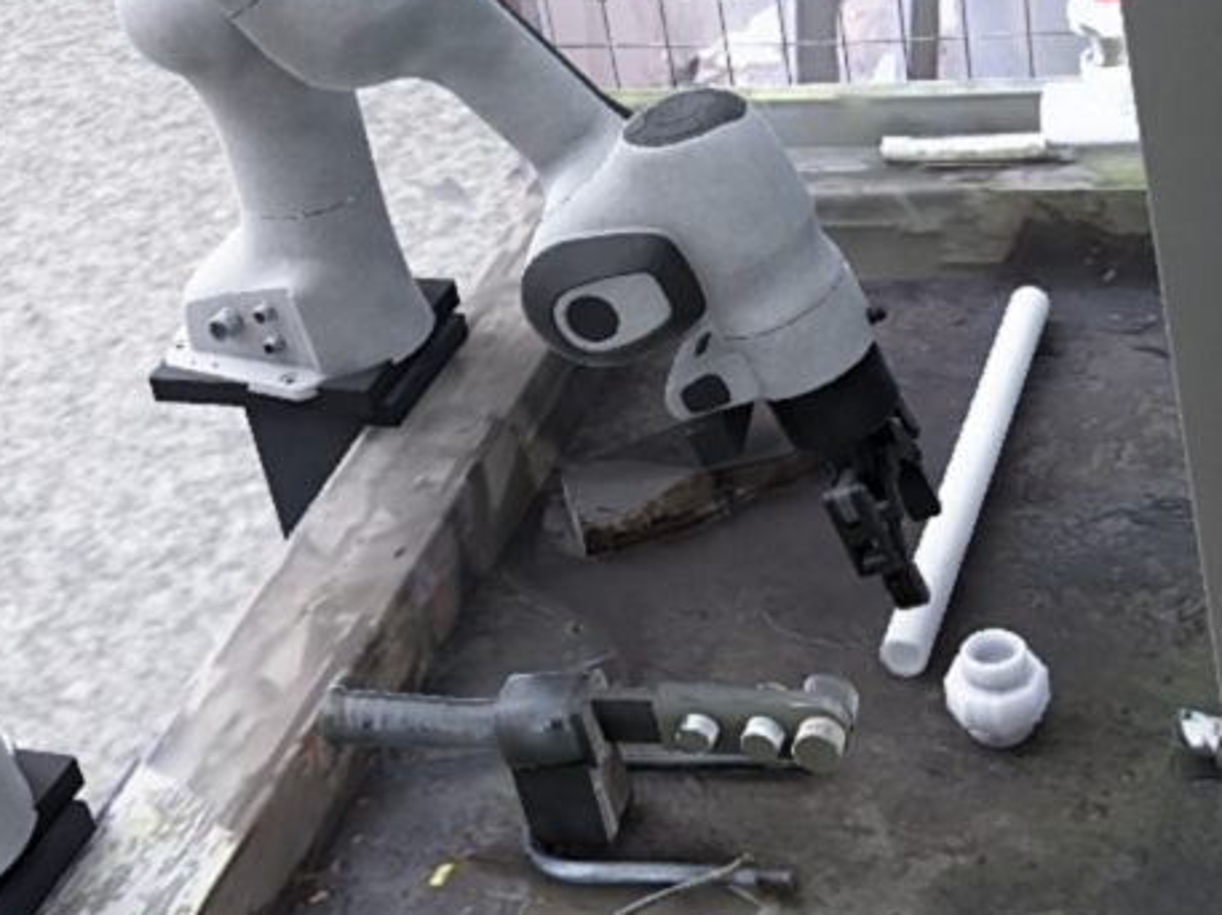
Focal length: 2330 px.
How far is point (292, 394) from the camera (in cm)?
183.4
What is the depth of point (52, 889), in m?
1.463
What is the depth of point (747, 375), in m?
1.363
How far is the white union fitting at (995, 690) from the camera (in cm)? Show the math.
Actual span ≈ 6.5 cm
Edges: (970, 730), (1024, 645)
Span in pixels = sqrt((1024 - 970)^2 + (730 - 645)^2) = 101 px
Depth = focal length * actual span / span in pixels = 2330 * 6.5 / 101 = 150.0 cm
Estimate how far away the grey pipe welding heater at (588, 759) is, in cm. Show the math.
Actual span ≈ 13.1 cm
Edges: (588, 674), (588, 882)
Span in pixels = 882 - 674 = 208 px
Depth = focal length * actual span / span in pixels = 2330 * 13.1 / 208 = 146.7 cm
